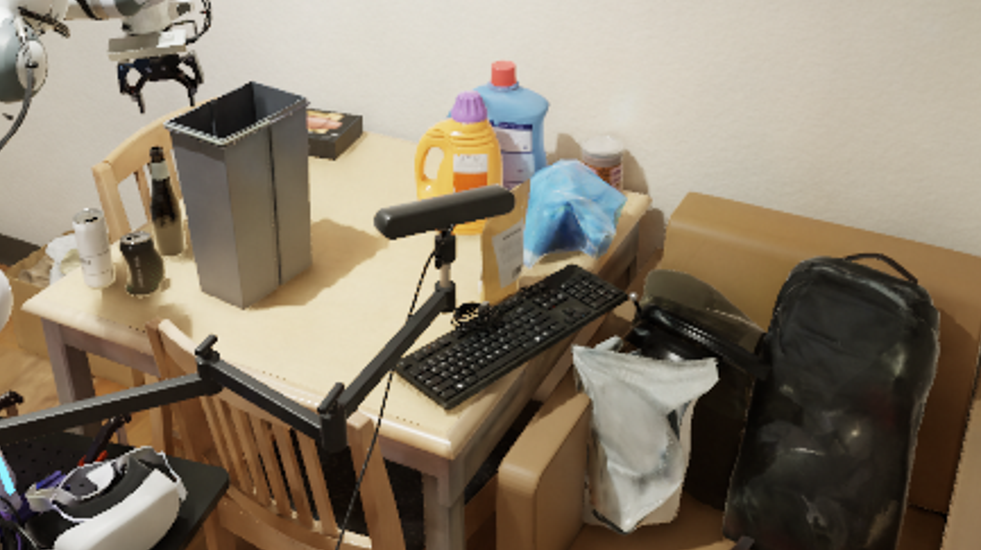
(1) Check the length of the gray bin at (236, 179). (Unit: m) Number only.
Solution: 0.38
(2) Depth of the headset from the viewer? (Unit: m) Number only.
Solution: 1.53
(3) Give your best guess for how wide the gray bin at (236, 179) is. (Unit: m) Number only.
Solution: 0.23
